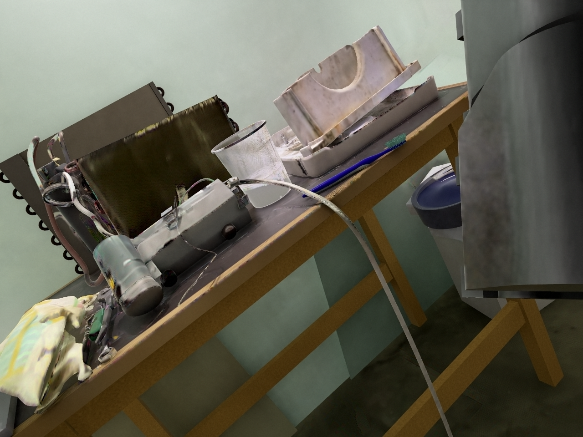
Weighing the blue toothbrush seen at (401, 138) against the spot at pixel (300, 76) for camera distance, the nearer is the blue toothbrush seen at (401, 138).
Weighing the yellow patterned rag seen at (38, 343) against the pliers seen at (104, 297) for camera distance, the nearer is the yellow patterned rag.
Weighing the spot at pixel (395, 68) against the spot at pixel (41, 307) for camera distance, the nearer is the spot at pixel (41, 307).
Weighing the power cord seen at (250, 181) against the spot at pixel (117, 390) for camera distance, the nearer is the spot at pixel (117, 390).
